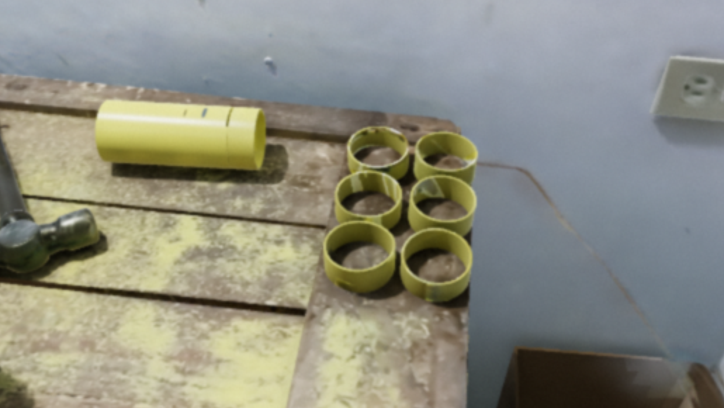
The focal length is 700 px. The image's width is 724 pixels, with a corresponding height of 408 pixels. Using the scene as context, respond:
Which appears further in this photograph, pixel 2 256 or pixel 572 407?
pixel 572 407

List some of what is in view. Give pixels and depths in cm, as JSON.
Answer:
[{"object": "yellow plastic pipe", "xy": [189, 145], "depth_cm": 56.5}, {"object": "ball peen hammer", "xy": [10, 249], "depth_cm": 49.8}, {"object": "yellow hollow cylinder", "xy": [242, 151], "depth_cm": 56.4}, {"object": "wall outlet", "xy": [714, 90], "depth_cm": 65.8}]

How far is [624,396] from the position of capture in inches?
38.91

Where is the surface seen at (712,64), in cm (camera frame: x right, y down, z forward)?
(33.4, -13.3, 64.0)

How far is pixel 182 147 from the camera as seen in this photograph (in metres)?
0.566

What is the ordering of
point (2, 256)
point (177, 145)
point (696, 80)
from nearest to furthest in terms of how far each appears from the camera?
point (2, 256)
point (177, 145)
point (696, 80)

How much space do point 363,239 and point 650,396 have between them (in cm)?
66.3

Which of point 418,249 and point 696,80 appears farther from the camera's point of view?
point 696,80

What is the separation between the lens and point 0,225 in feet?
1.707

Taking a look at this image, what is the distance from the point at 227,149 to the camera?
1.853 feet

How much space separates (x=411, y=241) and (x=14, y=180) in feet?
1.029

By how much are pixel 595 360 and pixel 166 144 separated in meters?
0.657

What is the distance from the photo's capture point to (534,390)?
3.283 feet

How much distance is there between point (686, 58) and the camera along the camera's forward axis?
64.1 cm

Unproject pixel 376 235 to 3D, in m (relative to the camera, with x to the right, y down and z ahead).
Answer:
(0.011, 0.024, 0.521)

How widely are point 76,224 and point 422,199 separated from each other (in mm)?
258

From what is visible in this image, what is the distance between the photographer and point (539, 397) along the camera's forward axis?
1.012 metres

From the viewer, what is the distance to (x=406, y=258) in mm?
514
